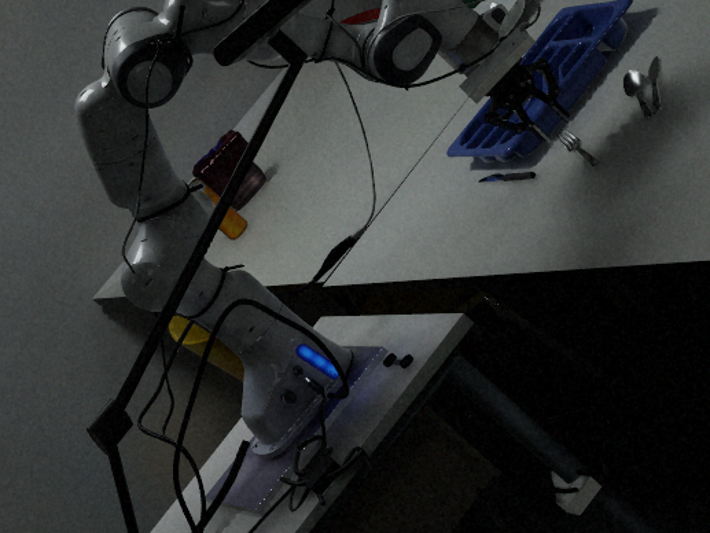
Input: Estimate depth: the point at (x=192, y=337). Answer in metres.
Output: 4.87
Input: Along the viewing direction, how far away is the silver spoon at (x=633, y=80) (metres)?
Output: 3.86
Input: Please tell me whether the point at (x=621, y=177) or the point at (x=319, y=157) is farther from the camera.
Output: point at (x=319, y=157)
Input: I'm wondering how far the point at (x=453, y=26) is from the silver spoon at (x=633, y=80). Answer in metres.
Output: 0.34
Input: Tell me the distance from the viewpoint to the point at (x=453, y=26). Answer in metres.
Output: 3.70
